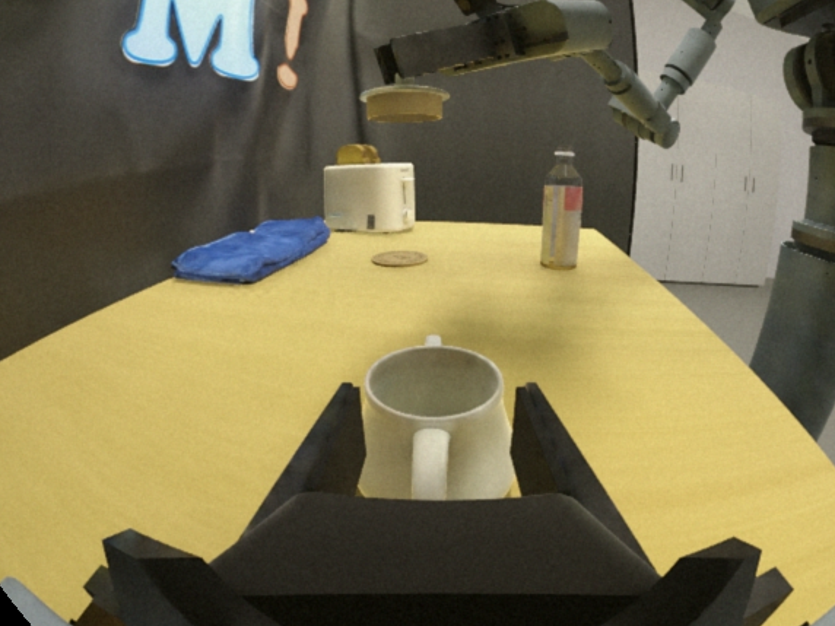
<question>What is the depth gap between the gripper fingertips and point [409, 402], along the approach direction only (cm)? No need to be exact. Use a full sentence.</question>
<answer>The remaining forward travel before the fingers are even with point [409, 402] is 8 centimeters.</answer>
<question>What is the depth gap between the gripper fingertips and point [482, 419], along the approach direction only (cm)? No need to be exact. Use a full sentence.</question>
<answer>The remaining forward travel before the fingers are even with point [482, 419] is 2 centimeters.</answer>
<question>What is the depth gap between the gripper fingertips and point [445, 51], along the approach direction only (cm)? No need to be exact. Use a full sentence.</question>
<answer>The remaining forward travel before the fingers are even with point [445, 51] is 15 centimeters.</answer>
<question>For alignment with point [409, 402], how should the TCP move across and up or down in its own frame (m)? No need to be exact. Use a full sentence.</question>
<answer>In the gripper's own frame, pointing the fingers straight at point [409, 402] calls for a shift of 0.02 meters to the left and 0.04 meters down.</answer>
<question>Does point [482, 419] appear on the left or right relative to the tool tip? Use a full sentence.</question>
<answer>Aligning the TCP with point [482, 419] requires a shift to the right.</answer>
